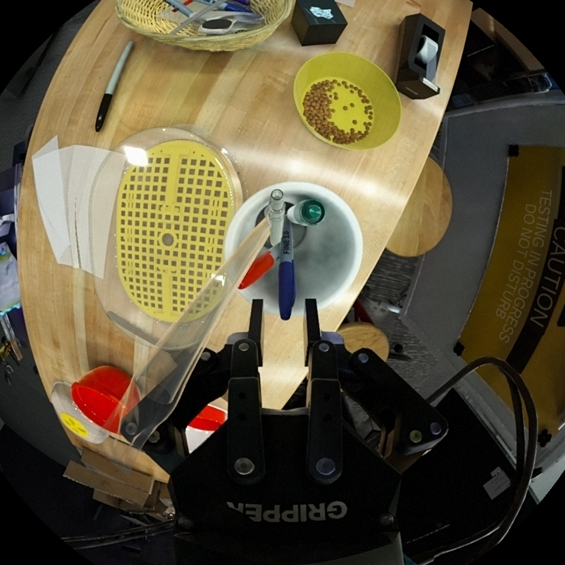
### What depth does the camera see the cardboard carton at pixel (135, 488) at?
It's roughly 0.453 meters from the lens.

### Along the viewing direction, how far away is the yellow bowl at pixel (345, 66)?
The yellow bowl at pixel (345, 66) sits about 0.177 meters away.

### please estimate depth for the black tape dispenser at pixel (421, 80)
That's 0.152 meters.

